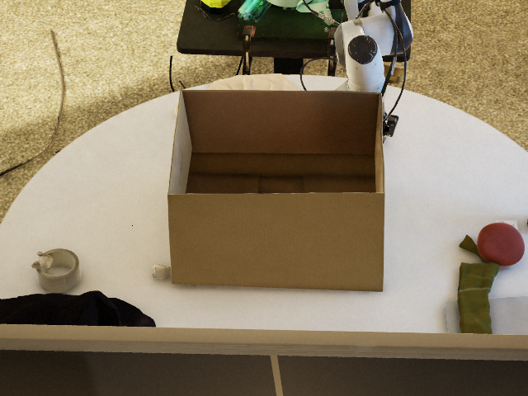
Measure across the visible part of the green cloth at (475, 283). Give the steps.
Physical span ≈ 7.3 cm
Endpoints: (458, 283), (492, 284)
Span in pixels = √((492 - 458)² + (284 - 283)²) = 34 px
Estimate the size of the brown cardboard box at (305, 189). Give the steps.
Physical span ≈ 48.6 cm
Endpoints: (168, 188), (385, 191)
Span in pixels = √((385 - 168)² + (191 - 188)²) = 217 px
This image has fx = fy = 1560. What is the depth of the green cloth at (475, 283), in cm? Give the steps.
Distance from the camera = focal length · physical span / span in pixels = 1560 · 7.3 / 34 = 334.9 cm
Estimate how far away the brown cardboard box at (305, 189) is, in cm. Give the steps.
Distance from the camera = focal length · physical span / span in pixels = 1560 · 48.6 / 217 = 349.4 cm
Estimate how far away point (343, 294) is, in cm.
343.0
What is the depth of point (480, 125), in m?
3.851
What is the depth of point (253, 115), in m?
3.591
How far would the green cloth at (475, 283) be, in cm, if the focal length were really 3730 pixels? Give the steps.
Distance from the camera = focal length · physical span / span in pixels = 3730 · 7.3 / 34 = 800.9 cm
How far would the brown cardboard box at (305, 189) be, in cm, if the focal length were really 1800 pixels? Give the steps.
Distance from the camera = focal length · physical span / span in pixels = 1800 · 48.6 / 217 = 403.1 cm
